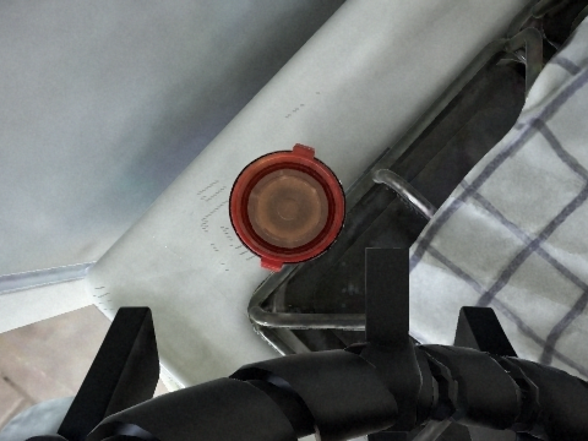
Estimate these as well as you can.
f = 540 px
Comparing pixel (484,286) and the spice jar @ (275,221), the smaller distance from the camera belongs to the spice jar @ (275,221).
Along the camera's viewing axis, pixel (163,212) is 29.2 centimeters out.
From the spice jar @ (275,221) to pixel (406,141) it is 12.4 centimeters.
